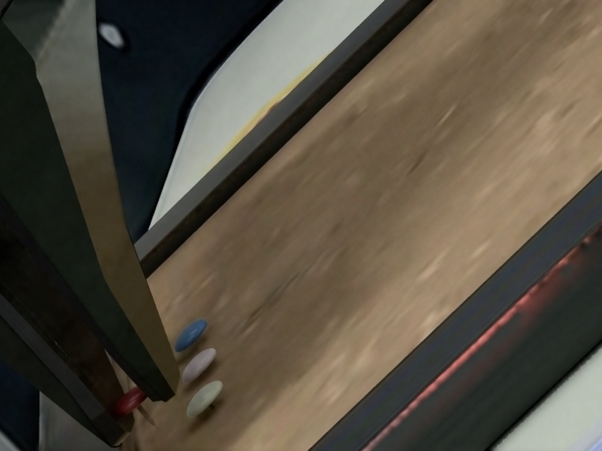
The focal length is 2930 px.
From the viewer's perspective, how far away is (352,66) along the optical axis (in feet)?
2.48

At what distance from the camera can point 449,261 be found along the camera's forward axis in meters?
0.56

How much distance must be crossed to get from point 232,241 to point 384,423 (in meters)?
0.23

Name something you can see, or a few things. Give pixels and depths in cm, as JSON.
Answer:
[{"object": "blue thumbtack", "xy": [190, 335], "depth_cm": 65.9}, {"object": "red thumbtack", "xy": [134, 401], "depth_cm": 57.6}, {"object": "white thumbtack", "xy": [199, 406], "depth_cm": 60.6}]

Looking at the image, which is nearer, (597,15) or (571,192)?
(571,192)

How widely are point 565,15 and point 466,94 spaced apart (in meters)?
0.03

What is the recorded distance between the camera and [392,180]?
0.64 meters

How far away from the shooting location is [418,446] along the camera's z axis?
1.623ft

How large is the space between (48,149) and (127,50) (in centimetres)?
41.7

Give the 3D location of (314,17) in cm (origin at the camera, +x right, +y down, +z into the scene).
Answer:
(0.4, -6.6, 93.1)

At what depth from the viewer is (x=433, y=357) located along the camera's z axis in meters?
0.50

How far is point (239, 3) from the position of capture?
1.00m

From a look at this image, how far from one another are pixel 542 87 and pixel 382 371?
0.09m

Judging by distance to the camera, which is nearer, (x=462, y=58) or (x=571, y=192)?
(x=571, y=192)

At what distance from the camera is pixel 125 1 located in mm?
984

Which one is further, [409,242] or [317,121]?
[317,121]

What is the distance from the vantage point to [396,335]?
1.802 ft

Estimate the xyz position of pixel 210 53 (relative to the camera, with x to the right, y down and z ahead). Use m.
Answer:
(-0.031, -0.059, 0.999)
